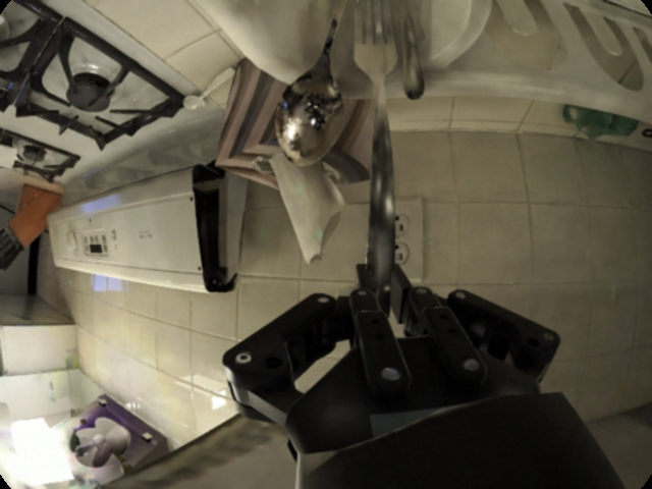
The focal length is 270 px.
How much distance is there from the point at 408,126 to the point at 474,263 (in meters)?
0.214

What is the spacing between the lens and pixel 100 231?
41.7 centimetres

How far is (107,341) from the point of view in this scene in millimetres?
551

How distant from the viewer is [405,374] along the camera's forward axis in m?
0.068

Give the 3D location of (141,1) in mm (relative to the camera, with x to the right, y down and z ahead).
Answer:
(-164, -216, 134)

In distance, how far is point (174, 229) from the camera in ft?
1.094

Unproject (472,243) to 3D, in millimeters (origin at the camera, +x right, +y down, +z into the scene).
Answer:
(192, -1, 327)

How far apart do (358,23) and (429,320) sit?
161 millimetres

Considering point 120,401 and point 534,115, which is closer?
point 534,115

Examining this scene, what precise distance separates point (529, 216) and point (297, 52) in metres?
0.352

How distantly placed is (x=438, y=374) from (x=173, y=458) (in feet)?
1.076

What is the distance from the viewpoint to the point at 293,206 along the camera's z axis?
0.205 m

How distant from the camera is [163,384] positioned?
462 mm

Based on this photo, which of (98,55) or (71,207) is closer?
(98,55)

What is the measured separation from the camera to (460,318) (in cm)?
11.4

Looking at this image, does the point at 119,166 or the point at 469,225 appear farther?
the point at 119,166

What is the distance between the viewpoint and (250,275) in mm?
425
